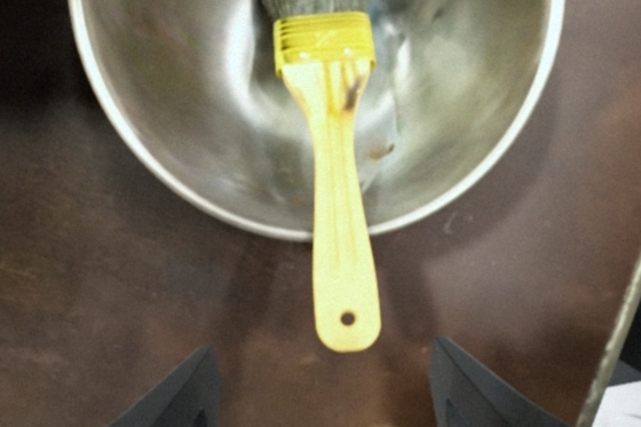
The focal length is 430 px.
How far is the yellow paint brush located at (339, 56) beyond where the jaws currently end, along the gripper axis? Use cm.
12.1 centimeters
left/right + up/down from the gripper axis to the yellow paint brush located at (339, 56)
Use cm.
0.9 centimeters right; 5.7 centimeters up
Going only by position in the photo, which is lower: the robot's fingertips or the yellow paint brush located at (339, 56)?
the robot's fingertips
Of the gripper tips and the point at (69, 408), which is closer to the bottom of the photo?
the point at (69, 408)
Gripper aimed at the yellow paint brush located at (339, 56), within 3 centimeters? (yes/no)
no
